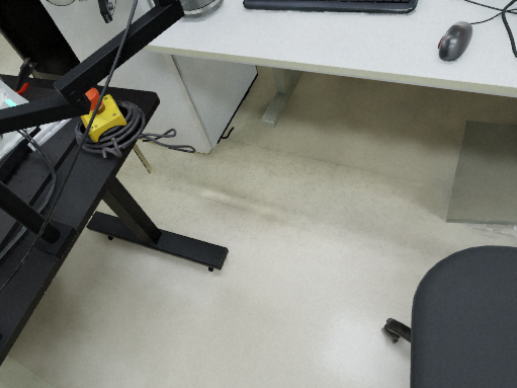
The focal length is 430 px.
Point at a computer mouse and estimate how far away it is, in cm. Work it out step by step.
Pixel: (446, 48)
Endpoints: (441, 59), (469, 23)
Size in the image = √((469 − 441)² + (59 − 23)²) = 46 px
Physical size ≈ 9.9 cm
Distance from the camera = focal length × physical size / size in the image = 430 × 9.9 / 46 = 92.5 cm
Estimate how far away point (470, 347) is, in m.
0.781
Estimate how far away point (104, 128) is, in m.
0.882
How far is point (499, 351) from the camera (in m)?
0.766
